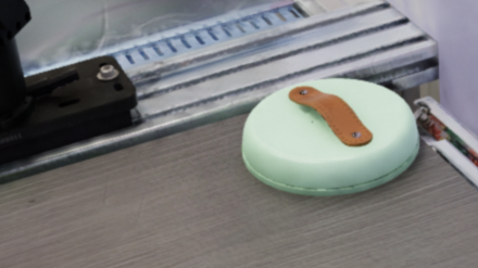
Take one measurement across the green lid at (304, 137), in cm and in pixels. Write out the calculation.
Real size ≈ 10.9 cm
Edges: (242, 137), (419, 137)
Apparent size = 419 - 242 = 177 px
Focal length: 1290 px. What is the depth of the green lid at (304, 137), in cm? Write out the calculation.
Depth = focal length · real size / apparent size = 1290 · 10.9 / 177 = 79.4 cm
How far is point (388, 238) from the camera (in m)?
0.732
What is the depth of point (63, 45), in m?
0.990
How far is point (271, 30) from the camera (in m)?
0.968
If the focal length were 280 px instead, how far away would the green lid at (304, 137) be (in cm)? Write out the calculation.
Depth = focal length · real size / apparent size = 280 · 10.9 / 177 = 17.2 cm
